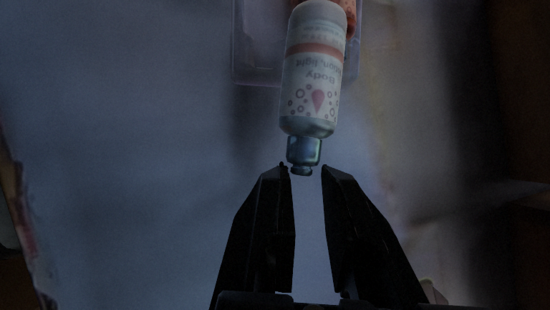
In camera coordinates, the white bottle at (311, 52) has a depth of 0.092 m.
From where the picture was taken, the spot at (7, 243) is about 0.188 m away.
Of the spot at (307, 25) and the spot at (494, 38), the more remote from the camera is the spot at (494, 38).
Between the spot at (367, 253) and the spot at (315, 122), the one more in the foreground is the spot at (367, 253).
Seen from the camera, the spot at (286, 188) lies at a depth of 0.072 m.
